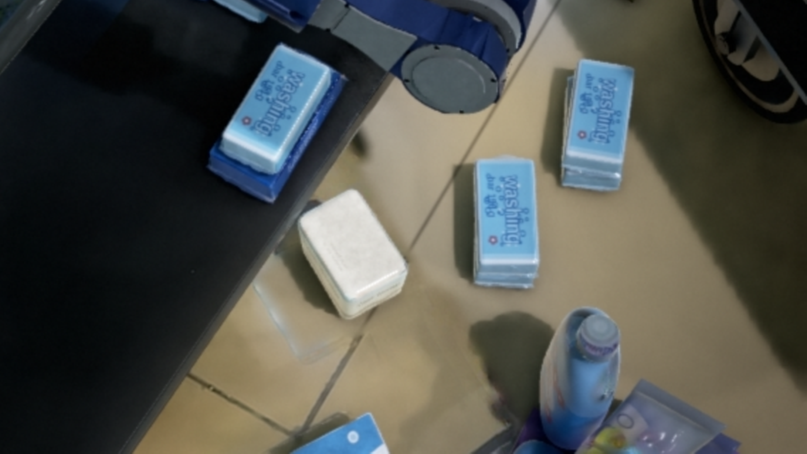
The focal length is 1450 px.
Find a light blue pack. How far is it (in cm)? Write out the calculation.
Location: (285, 85)
Opposite edges: (244, 163), (308, 55)
Size in pixels = √((308 − 244)² + (163 − 55)²) = 126 px
Actual size ≈ 10.5 cm
Depth = focal length × actual size ÷ size in pixels = 1450 × 10.5 ÷ 126 = 120.8 cm
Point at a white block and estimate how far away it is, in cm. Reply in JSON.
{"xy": [351, 233], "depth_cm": 117.3}
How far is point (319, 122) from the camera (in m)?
1.228
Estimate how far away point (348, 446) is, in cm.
113.9
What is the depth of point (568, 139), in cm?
125.1
